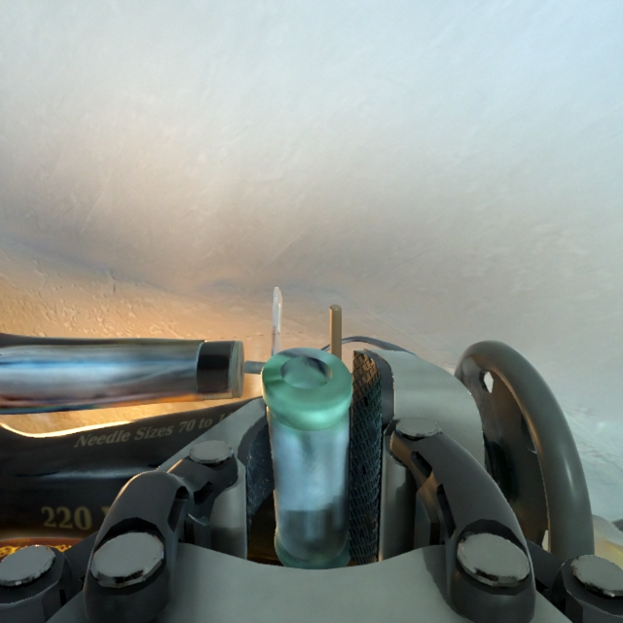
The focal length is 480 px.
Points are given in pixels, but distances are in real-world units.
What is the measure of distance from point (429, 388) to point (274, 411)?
3.6 cm

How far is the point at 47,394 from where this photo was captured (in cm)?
24.7

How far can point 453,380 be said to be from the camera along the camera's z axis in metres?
0.10

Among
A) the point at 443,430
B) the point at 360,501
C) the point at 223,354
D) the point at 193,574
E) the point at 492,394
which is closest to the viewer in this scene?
the point at 193,574

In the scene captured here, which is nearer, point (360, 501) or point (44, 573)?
point (44, 573)

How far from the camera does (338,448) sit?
0.378ft

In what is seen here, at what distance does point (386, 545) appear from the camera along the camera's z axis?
0.09 meters

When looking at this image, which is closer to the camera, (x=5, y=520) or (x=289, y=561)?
(x=289, y=561)

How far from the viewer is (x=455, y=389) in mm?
98

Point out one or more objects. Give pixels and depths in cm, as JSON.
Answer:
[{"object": "thread spool", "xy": [316, 502], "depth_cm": 12.0}]

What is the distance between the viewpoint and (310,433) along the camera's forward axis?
0.11 m

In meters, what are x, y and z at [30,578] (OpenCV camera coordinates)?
(-0.040, 0.038, 0.068)

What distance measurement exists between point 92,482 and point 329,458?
0.14 m

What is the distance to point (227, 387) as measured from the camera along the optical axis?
25.5 cm

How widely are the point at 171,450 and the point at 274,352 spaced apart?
0.267 ft

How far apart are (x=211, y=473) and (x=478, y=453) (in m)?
0.05

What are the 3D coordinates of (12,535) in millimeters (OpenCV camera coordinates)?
(-132, 99, 210)

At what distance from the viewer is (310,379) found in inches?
4.79
